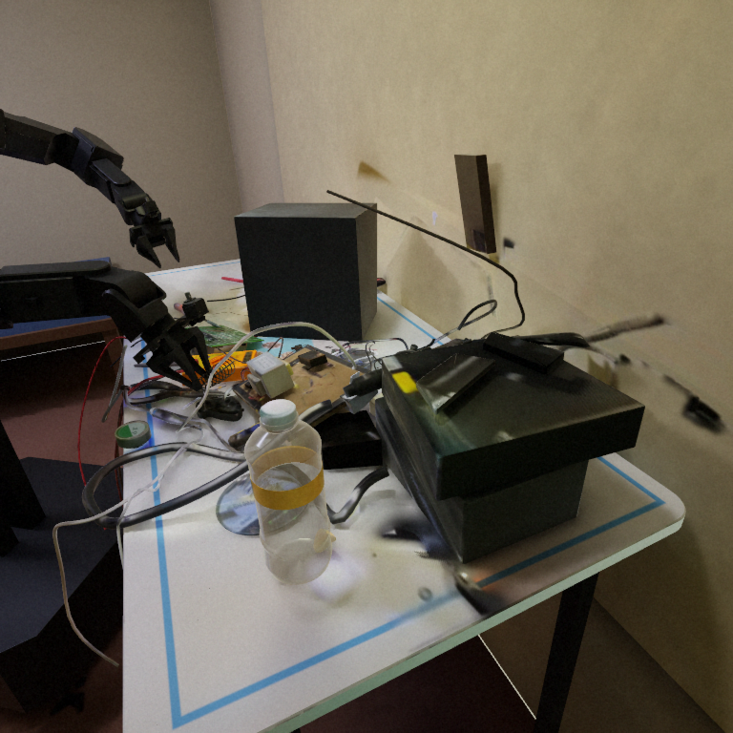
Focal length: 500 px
**Question:** Please determine how far apart the black box at (558, 420) and the clear plastic water bottle at (282, 449) are. Give it in centimetres. Number only.
**Answer:** 28.9

**Question:** how far apart the surface at (59, 658) and the surface at (4, 437)
Give it in centimetres. Number only.
**Answer:** 55.2

**Question:** Which one is closer to the lens, the black box at (558, 420) or the surface at (0, 701), in this image?
**Answer:** black box at (558, 420)

**Question:** What depth would a depth sensor at the camera report for the clear plastic water bottle at (282, 449) in centimetres? Number only.
**Answer:** 46.1

**Question:** Looking at this photo, what's the depth of the surface at (23, 432) in centimetres? Number only.
**Answer:** 224.2

**Question:** How far would I have to move to get from the surface at (31, 286) to the surface at (0, 701) in a straight line in centimetres? Number only.
**Answer:** 104.0

**Question:** Under 200 cm from the camera, the surface at (4, 437)? Yes or no?
**Answer:** Yes.

**Question:** Can you tell how far the surface at (104, 492) is from the camera in centimetres? Number only.
**Answer:** 148.8

